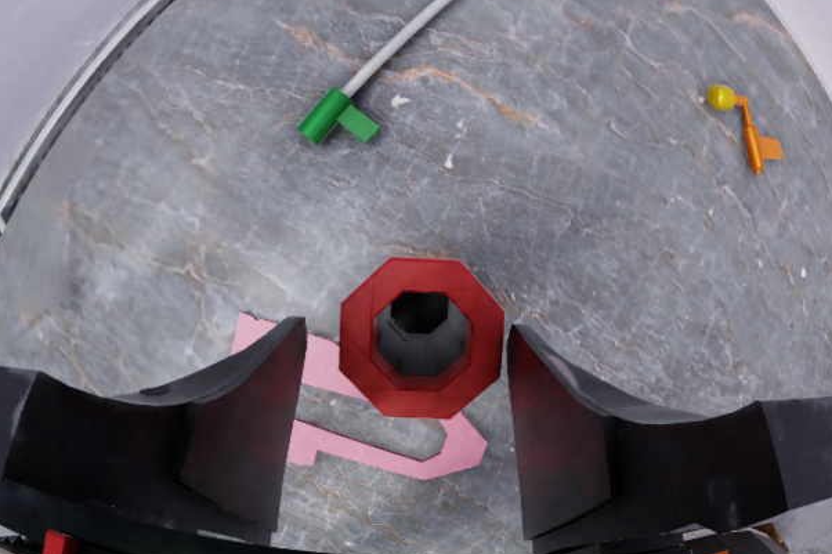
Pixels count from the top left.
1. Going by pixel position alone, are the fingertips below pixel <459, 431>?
No.
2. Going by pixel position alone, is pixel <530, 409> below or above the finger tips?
Below.
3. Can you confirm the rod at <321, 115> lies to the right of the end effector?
No.
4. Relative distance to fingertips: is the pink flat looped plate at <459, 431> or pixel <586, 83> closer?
The pink flat looped plate at <459, 431>.
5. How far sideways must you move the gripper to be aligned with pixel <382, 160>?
1.9 centimetres to the left.
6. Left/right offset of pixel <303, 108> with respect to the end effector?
6.7 centimetres to the left.
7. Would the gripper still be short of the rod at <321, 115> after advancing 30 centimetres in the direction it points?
No.
